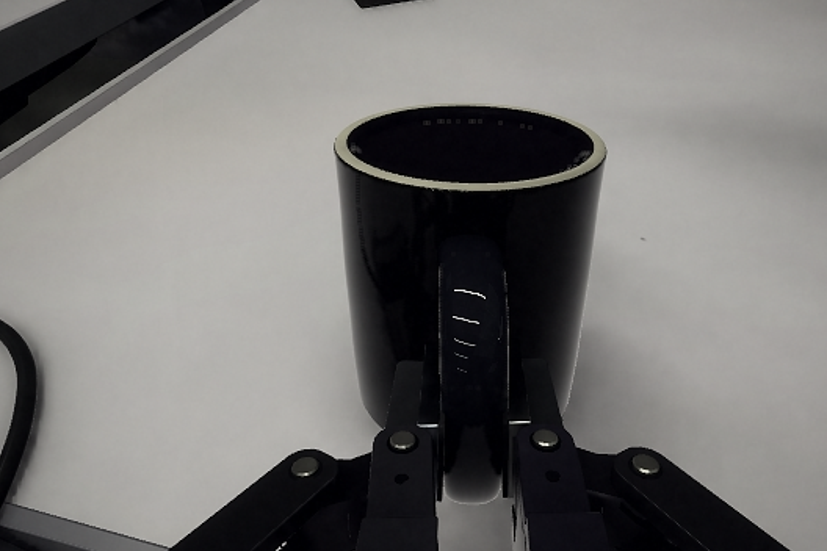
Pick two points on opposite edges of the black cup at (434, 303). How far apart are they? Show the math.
Physical size ~ 7.5 cm
Edges: (348, 303), (585, 303)
Size in the image = 585 - 348 = 237 px
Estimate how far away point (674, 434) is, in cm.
21.3
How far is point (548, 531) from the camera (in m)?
0.087
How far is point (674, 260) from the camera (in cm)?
28.3
